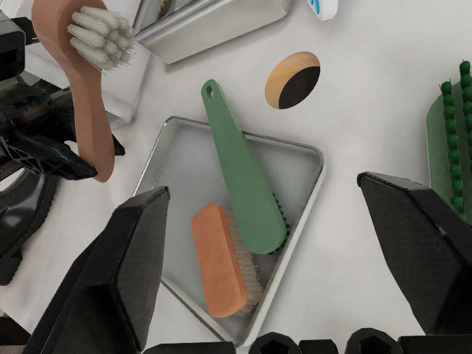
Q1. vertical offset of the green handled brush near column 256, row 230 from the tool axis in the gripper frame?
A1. 96mm down.

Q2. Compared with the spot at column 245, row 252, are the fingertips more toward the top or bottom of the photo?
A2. Top.

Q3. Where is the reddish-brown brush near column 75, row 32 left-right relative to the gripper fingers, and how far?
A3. 84mm to the left.

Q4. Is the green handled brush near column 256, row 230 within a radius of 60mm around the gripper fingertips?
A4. No.

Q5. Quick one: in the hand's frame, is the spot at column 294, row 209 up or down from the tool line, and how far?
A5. 89mm down.

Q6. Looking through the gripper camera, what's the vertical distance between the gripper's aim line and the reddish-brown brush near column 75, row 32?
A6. 41mm up.

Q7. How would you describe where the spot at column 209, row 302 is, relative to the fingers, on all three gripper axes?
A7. 29mm to the left / 141mm down / 57mm forward.

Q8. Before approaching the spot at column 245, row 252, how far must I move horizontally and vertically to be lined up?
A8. 1mm to the left / 124mm down.

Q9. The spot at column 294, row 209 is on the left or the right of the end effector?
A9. Right.

